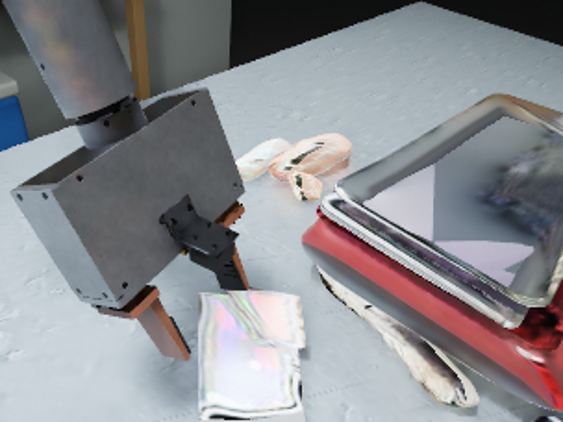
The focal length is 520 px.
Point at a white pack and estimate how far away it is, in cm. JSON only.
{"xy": [236, 358], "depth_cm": 48.6}
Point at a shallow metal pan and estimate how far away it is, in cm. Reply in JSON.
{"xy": [515, 189], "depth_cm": 52.2}
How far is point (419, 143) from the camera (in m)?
0.549
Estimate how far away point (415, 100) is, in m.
0.982
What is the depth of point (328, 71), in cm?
105.0
